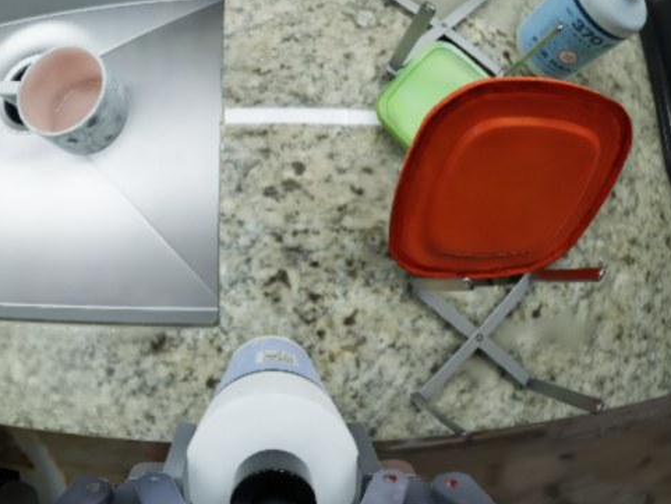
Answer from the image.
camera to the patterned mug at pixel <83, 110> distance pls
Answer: 0.452 meters
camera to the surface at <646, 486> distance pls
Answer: 1.355 meters
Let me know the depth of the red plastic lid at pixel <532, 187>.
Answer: 0.273 meters
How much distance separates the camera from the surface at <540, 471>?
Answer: 1.281 meters
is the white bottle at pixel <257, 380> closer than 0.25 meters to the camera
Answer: yes
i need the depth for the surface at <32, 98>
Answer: 0.393 meters
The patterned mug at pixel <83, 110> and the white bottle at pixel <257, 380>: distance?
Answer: 0.440 meters
